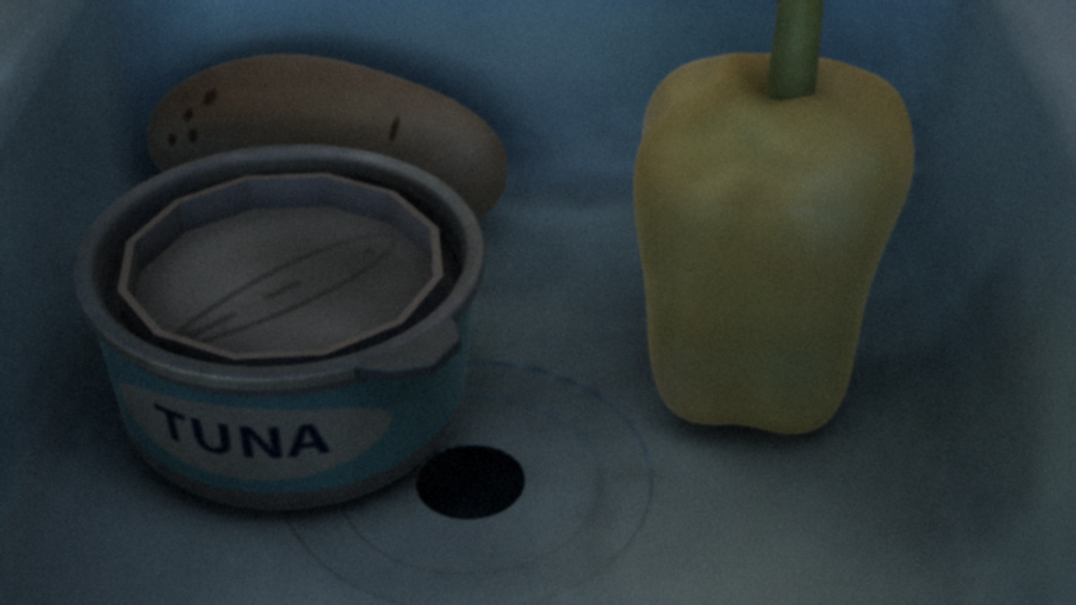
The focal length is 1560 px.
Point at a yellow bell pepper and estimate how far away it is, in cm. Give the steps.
Pixel: (757, 164)
Edge pixels: (633, 197), (893, 227)
Size in pixels = sqrt((893 - 633)**2 + (227 - 197)**2) = 262 px
Actual size ~ 4.0 cm
Depth = focal length * actual size / size in pixels = 1560 * 4.0 / 262 = 23.8 cm
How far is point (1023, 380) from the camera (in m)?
0.25
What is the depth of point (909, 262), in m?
0.30
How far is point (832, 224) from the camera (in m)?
0.23
